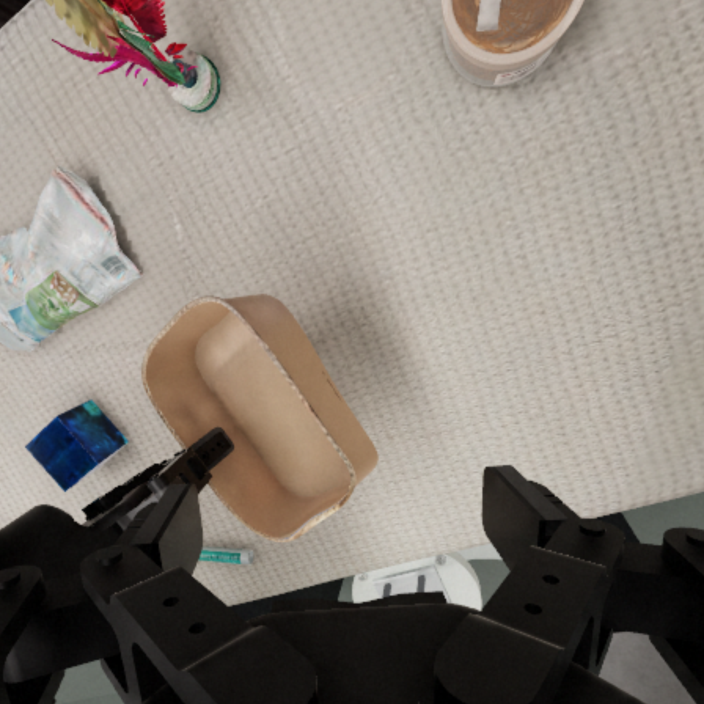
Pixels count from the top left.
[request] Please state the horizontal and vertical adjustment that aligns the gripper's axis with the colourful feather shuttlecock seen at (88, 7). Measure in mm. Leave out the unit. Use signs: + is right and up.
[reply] (-142, 222)
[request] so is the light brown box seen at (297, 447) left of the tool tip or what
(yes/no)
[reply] Yes.
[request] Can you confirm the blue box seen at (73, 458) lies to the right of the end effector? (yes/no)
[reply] No.
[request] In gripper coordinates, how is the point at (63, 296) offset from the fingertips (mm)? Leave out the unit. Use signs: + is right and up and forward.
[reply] (-246, 48, 353)
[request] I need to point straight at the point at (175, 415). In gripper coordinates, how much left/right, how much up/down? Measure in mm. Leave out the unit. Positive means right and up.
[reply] (-108, -31)
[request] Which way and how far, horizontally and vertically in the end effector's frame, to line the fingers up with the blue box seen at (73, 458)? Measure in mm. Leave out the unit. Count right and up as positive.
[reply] (-254, -112)
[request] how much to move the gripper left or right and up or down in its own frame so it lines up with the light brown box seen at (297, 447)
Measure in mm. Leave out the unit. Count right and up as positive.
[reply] (-20, -59)
